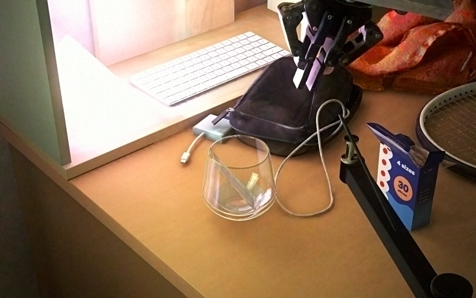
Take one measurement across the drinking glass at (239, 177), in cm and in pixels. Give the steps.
Actual span ≈ 11.5 cm
Edge pixels: (239, 134), (239, 220)
Span in the image = 220 - 134 = 86 px
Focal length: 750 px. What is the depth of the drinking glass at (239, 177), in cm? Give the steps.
Distance = focal length · actual span / span in the image = 750 · 11.5 / 86 = 100.3 cm
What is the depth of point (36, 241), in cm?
135.8
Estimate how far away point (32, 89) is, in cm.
105.2
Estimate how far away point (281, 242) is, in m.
0.96
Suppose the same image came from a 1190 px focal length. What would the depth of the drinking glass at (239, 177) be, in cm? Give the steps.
Distance = focal length · actual span / span in the image = 1190 · 11.5 / 86 = 159.1 cm
